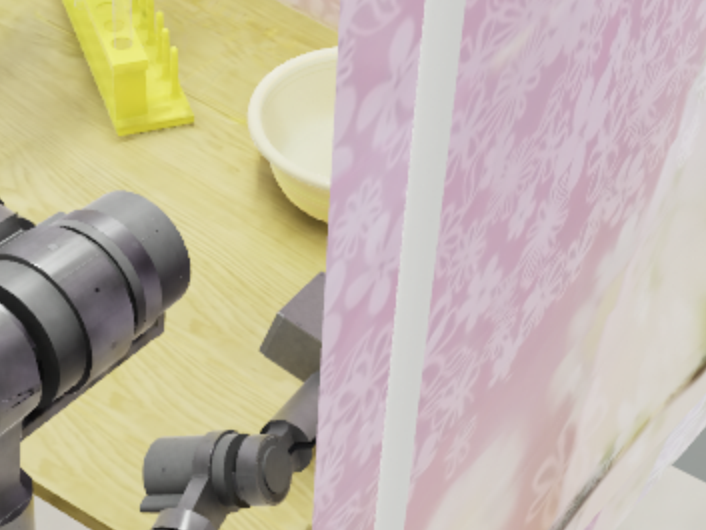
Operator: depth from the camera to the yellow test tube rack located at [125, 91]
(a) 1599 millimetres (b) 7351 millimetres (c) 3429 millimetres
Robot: (a) 1599 millimetres
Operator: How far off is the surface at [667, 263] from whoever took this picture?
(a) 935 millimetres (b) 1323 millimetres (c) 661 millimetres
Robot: (b) 1323 millimetres
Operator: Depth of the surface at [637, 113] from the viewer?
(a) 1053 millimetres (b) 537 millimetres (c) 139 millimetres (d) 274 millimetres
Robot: (a) 1053 millimetres
